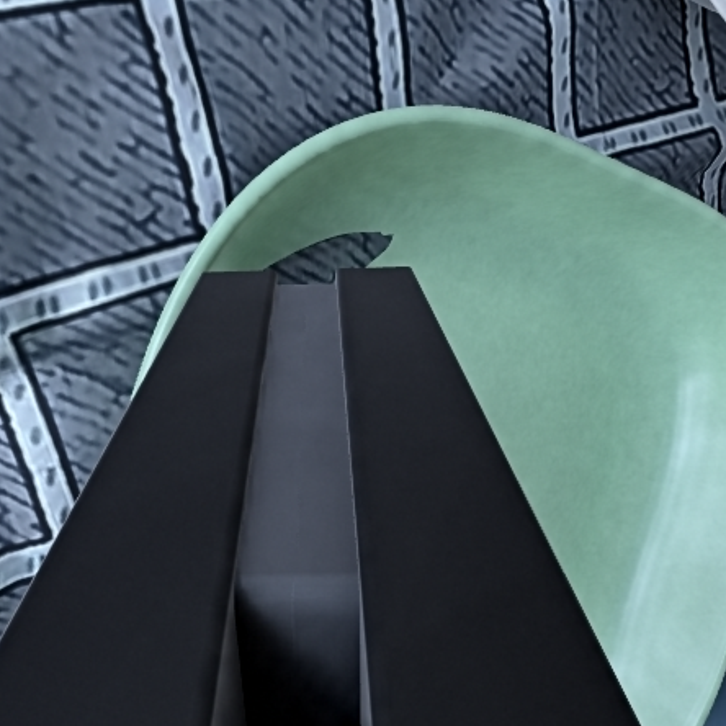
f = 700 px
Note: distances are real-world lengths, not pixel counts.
**How much is the distance from the spot at pixel (244, 237) to the spot at pixel (708, 676)? No need to be exact. Reply in plain English.**
My estimate is 15 cm.

**Quick one: depth of the spot at pixel (20, 98)? No need to be exact. Reply in plain English.**
Looks like 10 cm.

**Give me the depth of the spot at pixel (587, 360). No need to be exact. Reply in plain English.**
Close to 16 cm.

**Distance of the spot at pixel (708, 676) from the lens? No need to be exact. Reply in plain English.**
Somewhere near 17 cm.

**In terms of distance to the camera, which is greater: the spot at pixel (664, 277) or the spot at pixel (112, 139)? Reply in plain English.**
The spot at pixel (664, 277) lies farther out.

**Give me the direct distance from the spot at pixel (20, 98) to the spot at pixel (587, 360). No need to be exact. Reply in plain English.**
Just about 12 cm.

**How far is the spot at pixel (244, 237) from where the picture was taken? No need to be exact. Reply in plain English.**
It's 10 cm away.

**How far from the spot at pixel (112, 139) is the spot at pixel (664, 277)? No need to be exact. Reply in plain English.**
It's about 12 cm.

